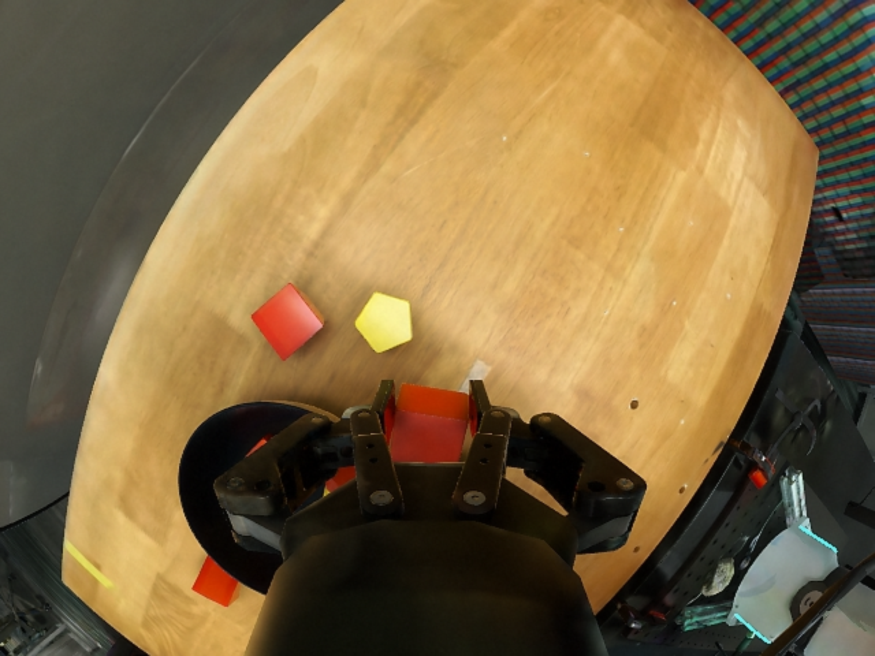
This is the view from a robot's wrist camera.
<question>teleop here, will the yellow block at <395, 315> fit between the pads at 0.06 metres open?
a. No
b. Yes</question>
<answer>b</answer>
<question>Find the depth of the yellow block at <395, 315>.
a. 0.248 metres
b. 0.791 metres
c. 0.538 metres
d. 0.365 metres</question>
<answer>a</answer>
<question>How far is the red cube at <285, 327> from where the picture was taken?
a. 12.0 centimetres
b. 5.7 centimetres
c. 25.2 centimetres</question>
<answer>c</answer>
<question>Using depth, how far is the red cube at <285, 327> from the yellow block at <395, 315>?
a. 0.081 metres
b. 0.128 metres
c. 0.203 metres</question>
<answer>a</answer>
